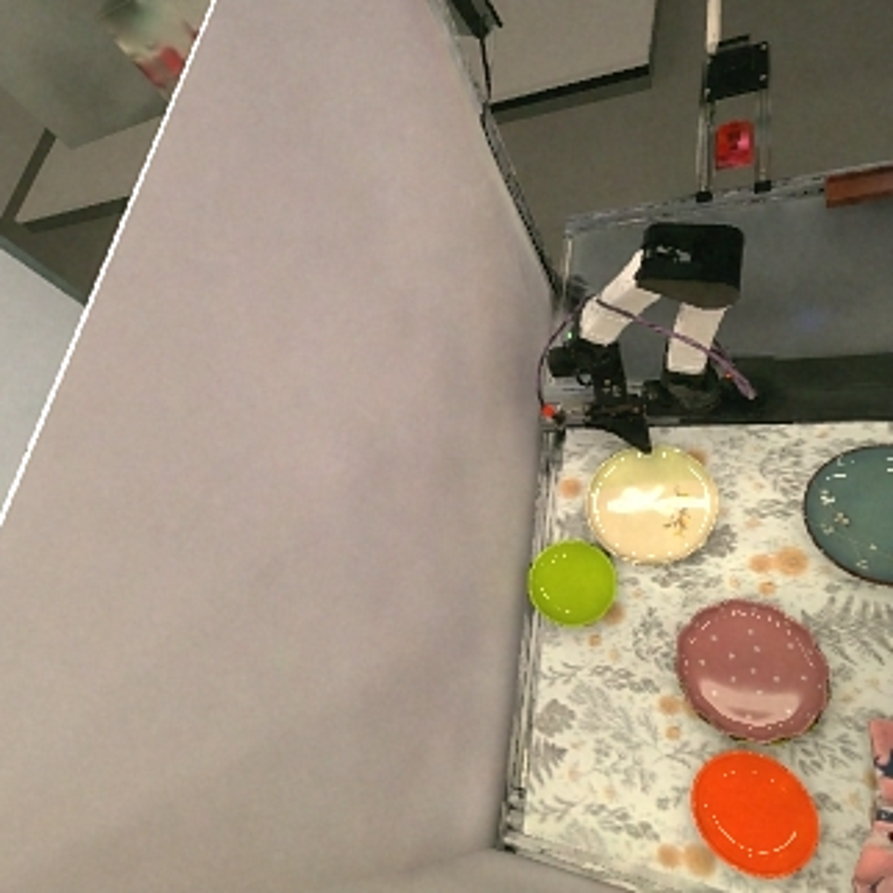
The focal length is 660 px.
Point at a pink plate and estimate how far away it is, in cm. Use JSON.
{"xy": [730, 672], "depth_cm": 97.4}
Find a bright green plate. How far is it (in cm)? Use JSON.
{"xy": [578, 578], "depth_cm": 115.3}
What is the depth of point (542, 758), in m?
1.069
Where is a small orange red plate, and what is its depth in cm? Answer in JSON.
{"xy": [741, 830], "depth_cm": 91.1}
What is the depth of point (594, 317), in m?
1.006
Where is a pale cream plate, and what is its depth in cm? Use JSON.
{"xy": [647, 519], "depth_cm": 112.6}
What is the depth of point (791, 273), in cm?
120.6
